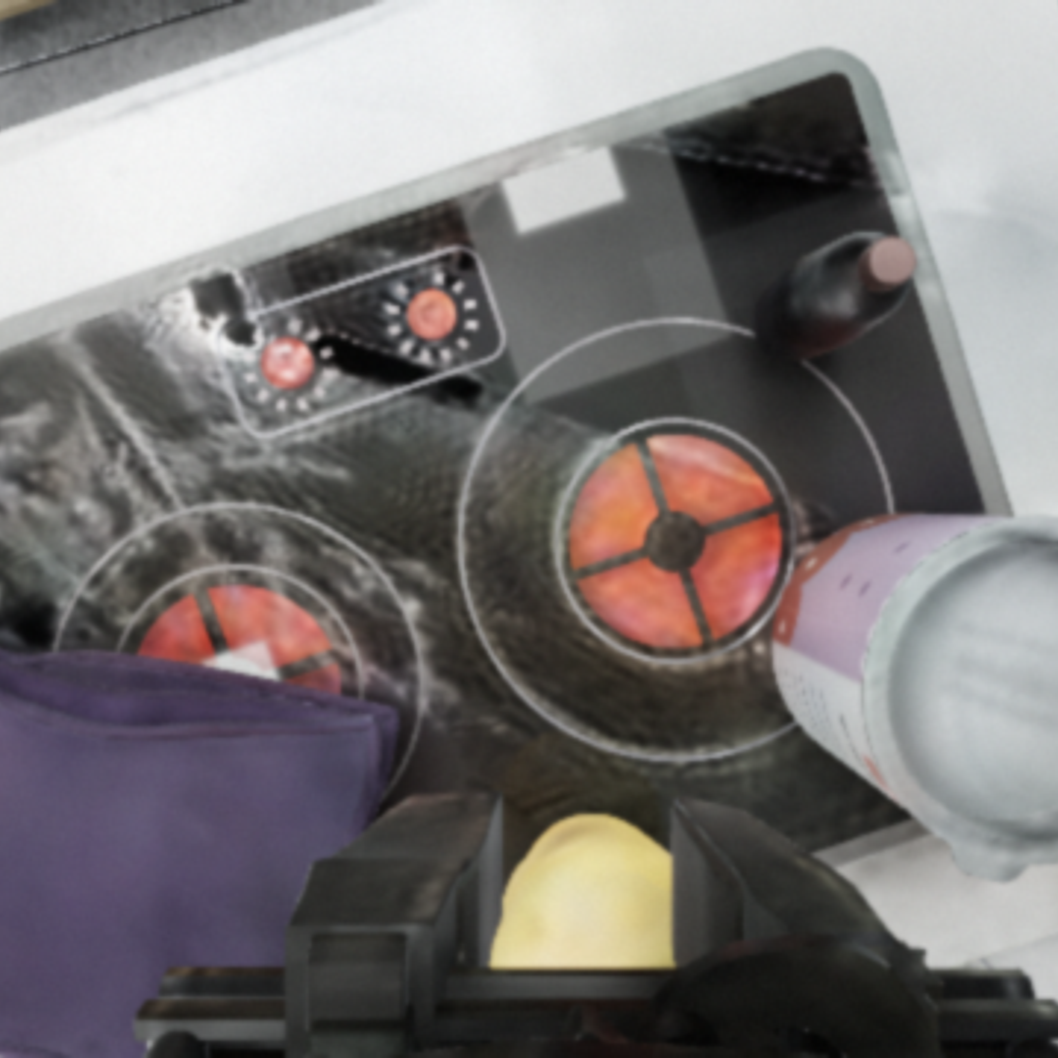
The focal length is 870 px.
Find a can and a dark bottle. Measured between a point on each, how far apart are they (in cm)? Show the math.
Can: pixel (894, 633), depth: about 15.8 cm
Dark bottle: pixel (847, 277), depth: about 16.3 cm
Difference in the image plane: about 6.6 cm
Depth difference = 16.3 - 15.8 = 0.5 cm
Total distance = sqrt(difference in the image plane^2 + depth difference^2) = sqrt(6.6^2 + 0.5^2) = 6.6 cm
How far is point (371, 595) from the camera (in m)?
0.21
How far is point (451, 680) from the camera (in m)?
0.21
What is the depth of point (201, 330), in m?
0.21
